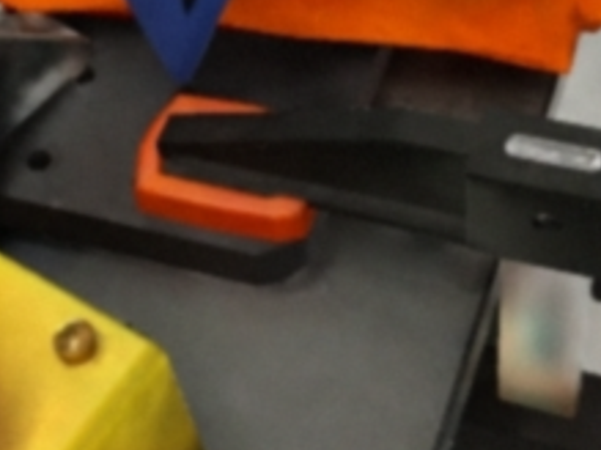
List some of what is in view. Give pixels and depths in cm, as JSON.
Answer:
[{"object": "bar clamp", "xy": [514, 429], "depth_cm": 38.1}]

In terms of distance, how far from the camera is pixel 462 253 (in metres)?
0.351

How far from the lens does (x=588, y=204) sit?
305 millimetres

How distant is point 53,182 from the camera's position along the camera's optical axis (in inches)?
13.98

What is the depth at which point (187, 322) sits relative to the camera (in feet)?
1.138

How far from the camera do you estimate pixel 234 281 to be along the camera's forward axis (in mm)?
352

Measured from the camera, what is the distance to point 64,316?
28.5 centimetres

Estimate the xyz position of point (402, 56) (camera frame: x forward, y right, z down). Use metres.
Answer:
(0.383, 0.024, -0.039)

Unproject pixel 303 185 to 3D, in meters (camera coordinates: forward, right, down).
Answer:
(0.339, 0.001, -0.008)

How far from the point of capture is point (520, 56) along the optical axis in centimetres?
36.2

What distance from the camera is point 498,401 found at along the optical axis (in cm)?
38.5

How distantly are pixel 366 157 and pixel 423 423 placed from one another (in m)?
0.054
